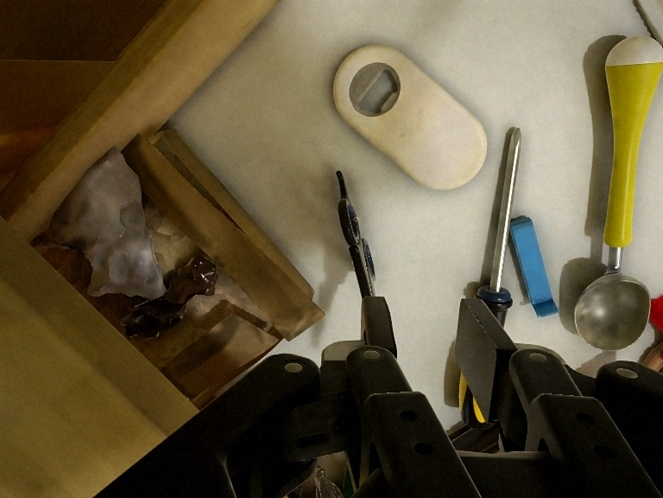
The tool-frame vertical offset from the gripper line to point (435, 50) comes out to 9.3 centimeters up.
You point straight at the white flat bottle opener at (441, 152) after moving 3.9 centimeters right and 3.5 centimeters up.
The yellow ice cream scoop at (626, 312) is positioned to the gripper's right.
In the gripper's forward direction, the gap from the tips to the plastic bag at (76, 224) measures 14.8 centimeters.
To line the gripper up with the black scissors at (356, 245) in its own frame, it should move 1.2 centimeters left and 1.6 centimeters down.
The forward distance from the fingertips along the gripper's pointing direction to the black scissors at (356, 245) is 14.1 centimeters.
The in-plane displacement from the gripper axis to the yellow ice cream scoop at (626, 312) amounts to 16.1 centimeters right and 6.4 centimeters down.
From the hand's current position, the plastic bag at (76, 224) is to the left.
